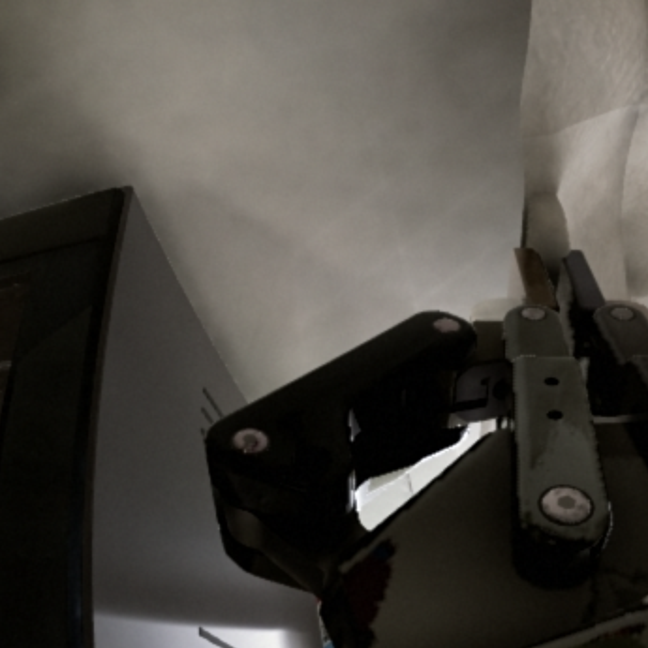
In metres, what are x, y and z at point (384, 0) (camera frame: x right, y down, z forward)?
(0.018, -0.113, 0.192)

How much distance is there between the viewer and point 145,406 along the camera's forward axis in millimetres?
190

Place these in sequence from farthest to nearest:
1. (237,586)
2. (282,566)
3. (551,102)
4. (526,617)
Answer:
(237,586) → (551,102) → (282,566) → (526,617)

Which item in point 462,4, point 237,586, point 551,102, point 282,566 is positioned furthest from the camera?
point 237,586

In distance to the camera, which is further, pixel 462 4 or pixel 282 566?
pixel 462 4

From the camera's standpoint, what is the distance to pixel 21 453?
157 millimetres

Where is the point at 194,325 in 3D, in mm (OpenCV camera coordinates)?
(-55, 2, 255)

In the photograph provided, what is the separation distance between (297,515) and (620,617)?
0.174ft

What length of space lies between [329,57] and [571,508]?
18.6 cm

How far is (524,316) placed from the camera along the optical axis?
0.117m

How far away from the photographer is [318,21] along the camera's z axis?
0.647 feet

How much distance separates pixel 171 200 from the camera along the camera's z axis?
0.809 ft

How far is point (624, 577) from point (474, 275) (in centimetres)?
23.1

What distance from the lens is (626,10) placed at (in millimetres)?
149

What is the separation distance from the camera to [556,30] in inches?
5.29

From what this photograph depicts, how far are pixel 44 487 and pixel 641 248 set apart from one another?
217 mm

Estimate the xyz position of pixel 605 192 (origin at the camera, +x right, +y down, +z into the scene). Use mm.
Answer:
(97, -44, 191)

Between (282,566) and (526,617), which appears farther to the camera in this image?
(282,566)

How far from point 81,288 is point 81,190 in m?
0.072

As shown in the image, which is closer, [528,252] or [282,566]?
[282,566]

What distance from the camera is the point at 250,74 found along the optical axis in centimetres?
21.0

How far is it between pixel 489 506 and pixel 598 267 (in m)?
0.146

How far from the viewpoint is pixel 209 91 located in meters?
0.214
